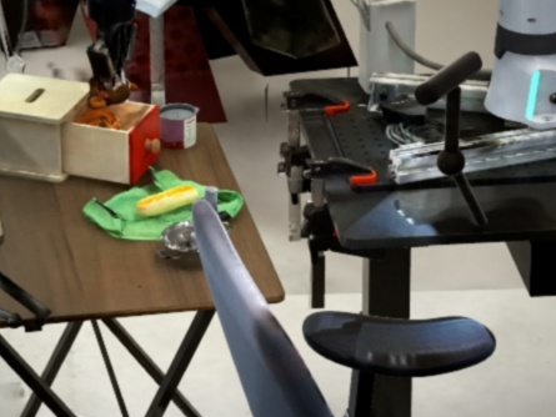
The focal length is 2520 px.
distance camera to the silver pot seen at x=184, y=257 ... 3.7 m
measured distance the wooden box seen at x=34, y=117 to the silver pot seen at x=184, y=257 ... 0.4 m
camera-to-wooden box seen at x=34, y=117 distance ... 3.9 m
